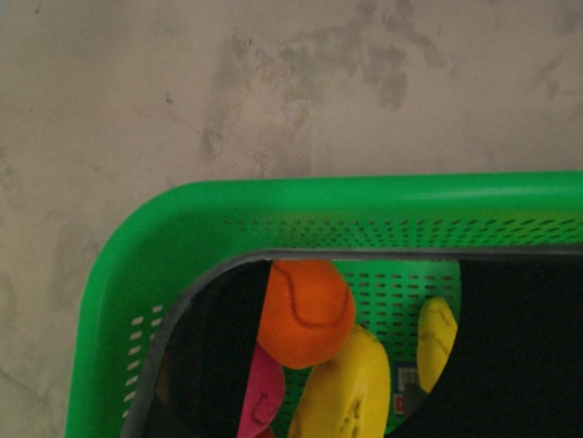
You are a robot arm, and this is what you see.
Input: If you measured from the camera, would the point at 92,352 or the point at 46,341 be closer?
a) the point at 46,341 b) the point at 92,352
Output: b
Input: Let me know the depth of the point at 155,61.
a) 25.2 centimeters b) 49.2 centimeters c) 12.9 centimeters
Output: a
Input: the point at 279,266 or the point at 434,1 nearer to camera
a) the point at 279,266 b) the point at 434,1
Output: a
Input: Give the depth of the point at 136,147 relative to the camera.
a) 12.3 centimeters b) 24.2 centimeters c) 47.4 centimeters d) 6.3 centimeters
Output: b
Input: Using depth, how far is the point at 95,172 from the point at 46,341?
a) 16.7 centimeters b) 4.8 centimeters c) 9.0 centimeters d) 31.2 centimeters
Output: a
